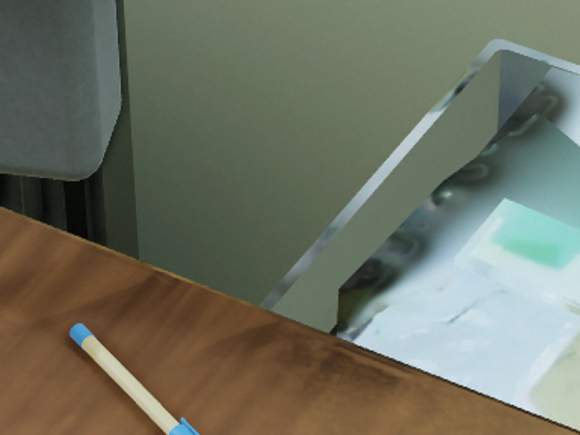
How far off is the blue capped beige pen at (165, 416) from whoever took this picture?
Options: 3.4 m | 1.6 m
1.6 m
Looking at this photo, what's the depth of the spot at (423, 277)?
Options: 4.0 m | 1.8 m | 2.7 m
1.8 m
Tell me the distance between the camera and the spot at (372, 212).
Options: 3.6 m | 2.6 m | 1.3 m | 1.8 m
1.8 m
What's the camera depth reading for the spot at (432, 317)?
Options: 0.9 m | 0.5 m | 0.3 m | 1.7 m
1.7 m
Does the spot at (461, 234) fall at a range of less than 0.73 m from the camera?
Options: No | Yes
No
What's the range from the camera to the spot at (405, 157)?
Options: 3.6 m | 1.8 m
1.8 m
What depth does the camera see the spot at (526, 89) at?
Options: 1.9 m | 1.1 m | 3.4 m
1.9 m
